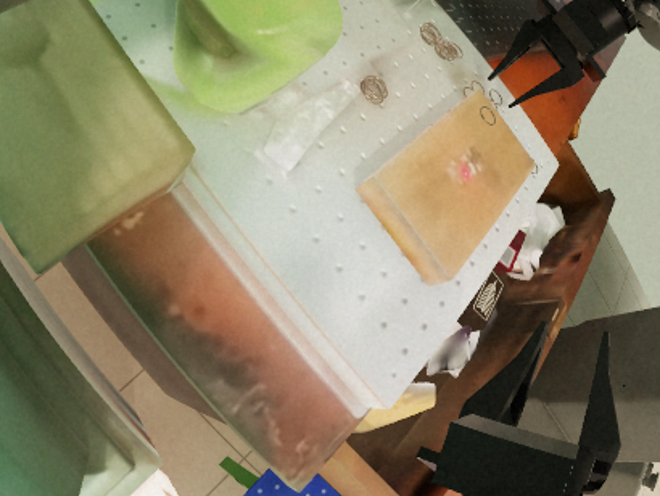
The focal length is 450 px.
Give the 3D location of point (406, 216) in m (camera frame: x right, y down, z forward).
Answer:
(0.052, -0.022, 0.304)

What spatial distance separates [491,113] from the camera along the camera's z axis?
38.6cm

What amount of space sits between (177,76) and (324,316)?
18.8 centimetres

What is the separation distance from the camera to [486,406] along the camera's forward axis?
0.198 metres

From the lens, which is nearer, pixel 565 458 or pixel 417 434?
pixel 565 458

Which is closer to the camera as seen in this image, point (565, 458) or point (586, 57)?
point (565, 458)

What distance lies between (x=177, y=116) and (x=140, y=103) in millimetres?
35

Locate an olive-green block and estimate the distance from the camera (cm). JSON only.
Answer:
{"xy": [97, 121], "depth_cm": 22.6}

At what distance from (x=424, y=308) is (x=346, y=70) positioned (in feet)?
0.662

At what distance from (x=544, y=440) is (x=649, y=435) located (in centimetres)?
51.6

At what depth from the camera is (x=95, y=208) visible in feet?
0.707

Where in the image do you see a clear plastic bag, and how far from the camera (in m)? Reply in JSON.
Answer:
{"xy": [285, 150], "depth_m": 0.299}

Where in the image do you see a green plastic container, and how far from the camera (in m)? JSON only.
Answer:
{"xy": [251, 44], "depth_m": 0.223}

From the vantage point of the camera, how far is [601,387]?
0.183 metres

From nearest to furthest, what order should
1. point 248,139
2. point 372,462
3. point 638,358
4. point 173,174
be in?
point 173,174 → point 248,139 → point 372,462 → point 638,358

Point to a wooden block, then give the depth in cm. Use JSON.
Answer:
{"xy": [462, 184], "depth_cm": 34.0}

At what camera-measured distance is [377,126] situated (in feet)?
1.148

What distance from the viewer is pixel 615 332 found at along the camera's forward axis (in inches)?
22.56

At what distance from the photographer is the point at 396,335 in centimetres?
30.8

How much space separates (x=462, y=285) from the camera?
349 millimetres

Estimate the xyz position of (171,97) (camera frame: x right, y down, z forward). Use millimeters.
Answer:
(-106, -100, 274)
